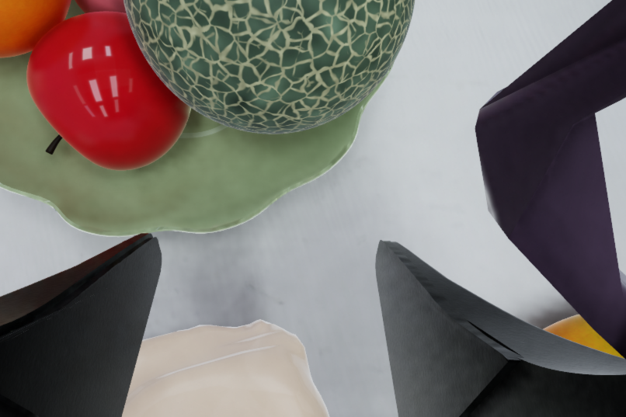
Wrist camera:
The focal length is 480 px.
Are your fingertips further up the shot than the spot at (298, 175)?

No.

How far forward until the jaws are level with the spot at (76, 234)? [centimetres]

7.1 cm.

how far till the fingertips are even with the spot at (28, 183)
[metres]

0.062 m.

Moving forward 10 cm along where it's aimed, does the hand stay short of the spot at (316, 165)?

No.

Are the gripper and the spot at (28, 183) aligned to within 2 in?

No.

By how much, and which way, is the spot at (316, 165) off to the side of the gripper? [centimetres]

1.8 cm right.

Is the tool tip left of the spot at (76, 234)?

No.

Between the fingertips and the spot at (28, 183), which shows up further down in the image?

The fingertips.

